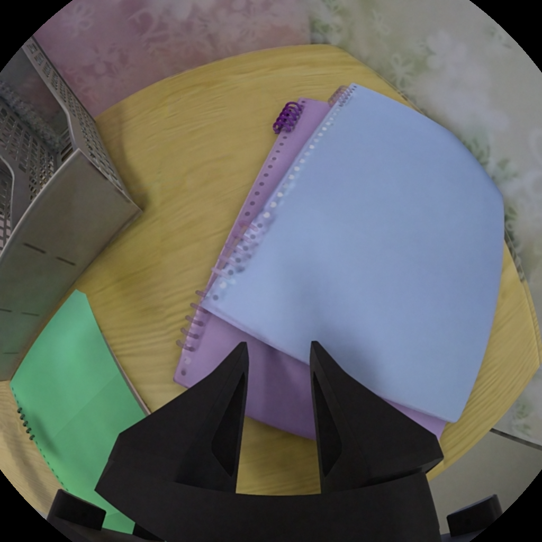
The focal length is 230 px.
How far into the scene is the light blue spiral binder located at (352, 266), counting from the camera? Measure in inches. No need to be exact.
About 6 in.
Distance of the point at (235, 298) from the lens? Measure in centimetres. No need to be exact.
About 15 cm.
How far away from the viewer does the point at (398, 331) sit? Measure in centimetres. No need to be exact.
About 14 cm.
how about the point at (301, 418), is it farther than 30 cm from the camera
No.
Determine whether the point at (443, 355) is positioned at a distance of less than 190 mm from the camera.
Yes.
